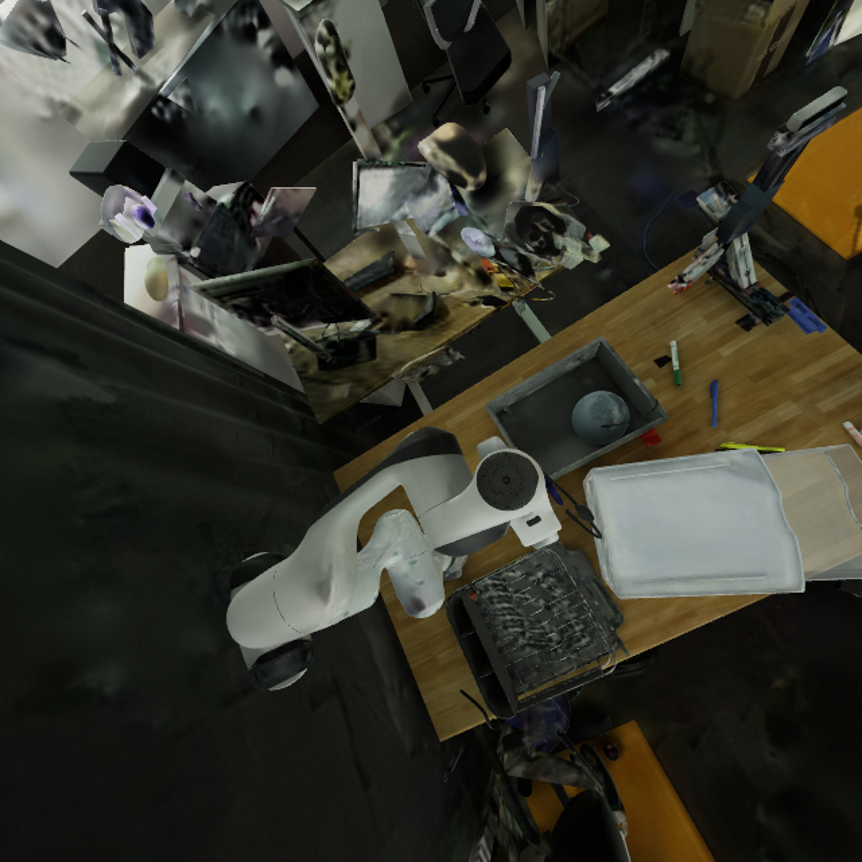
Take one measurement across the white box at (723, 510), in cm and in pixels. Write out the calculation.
Real size: about 27.7 cm
Edge pixels: (721, 451), (727, 594)
Size in pixels = sqrt((727 - 721)^2 + (594 - 451)^2) = 143 px
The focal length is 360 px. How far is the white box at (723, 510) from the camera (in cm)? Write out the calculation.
Distance from the camera = focal length * real size / size in pixels = 360 * 27.7 / 143 = 69.7 cm
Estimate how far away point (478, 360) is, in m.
2.10
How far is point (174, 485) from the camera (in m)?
0.80
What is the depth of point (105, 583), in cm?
59.2
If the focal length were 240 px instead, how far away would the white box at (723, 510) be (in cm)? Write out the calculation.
Distance from the camera = focal length * real size / size in pixels = 240 * 27.7 / 143 = 46.5 cm
